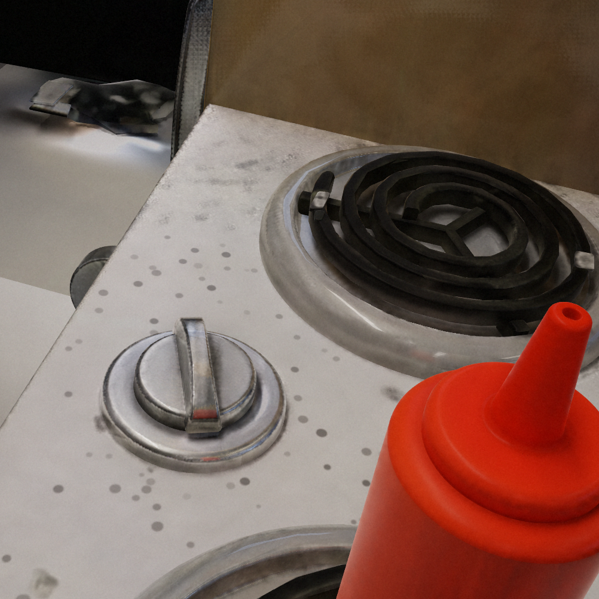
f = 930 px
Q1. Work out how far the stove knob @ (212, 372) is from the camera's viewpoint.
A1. 25.4 cm

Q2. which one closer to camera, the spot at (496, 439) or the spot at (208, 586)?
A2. The spot at (496, 439)

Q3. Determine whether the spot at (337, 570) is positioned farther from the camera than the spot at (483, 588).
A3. Yes

